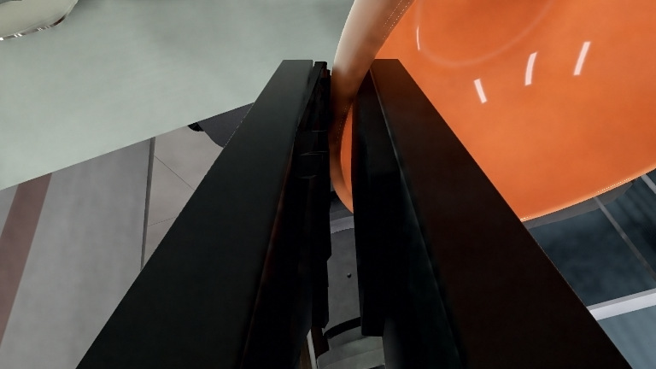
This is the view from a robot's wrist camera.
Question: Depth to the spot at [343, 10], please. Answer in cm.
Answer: 18.4cm

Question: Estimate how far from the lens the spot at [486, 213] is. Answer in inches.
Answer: 1.1in

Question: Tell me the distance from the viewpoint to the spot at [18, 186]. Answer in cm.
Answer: 57.4cm

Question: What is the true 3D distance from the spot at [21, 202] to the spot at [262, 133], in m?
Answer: 0.736m

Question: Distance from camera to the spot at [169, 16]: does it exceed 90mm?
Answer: yes

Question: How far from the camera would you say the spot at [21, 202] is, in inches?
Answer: 22.9in

